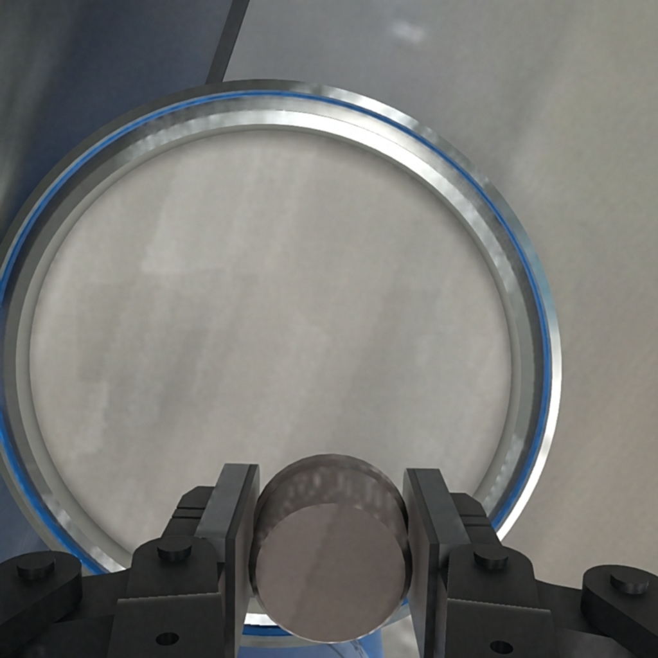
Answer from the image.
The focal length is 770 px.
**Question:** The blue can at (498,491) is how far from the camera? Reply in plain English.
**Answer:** It's roughly 219 mm from the lens.

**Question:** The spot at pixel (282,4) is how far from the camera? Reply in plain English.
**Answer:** It's roughly 390 mm from the lens.

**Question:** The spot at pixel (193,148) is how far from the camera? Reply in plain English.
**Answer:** It's roughly 208 mm from the lens.

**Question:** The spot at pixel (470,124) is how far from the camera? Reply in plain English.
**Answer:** It's roughly 400 mm from the lens.

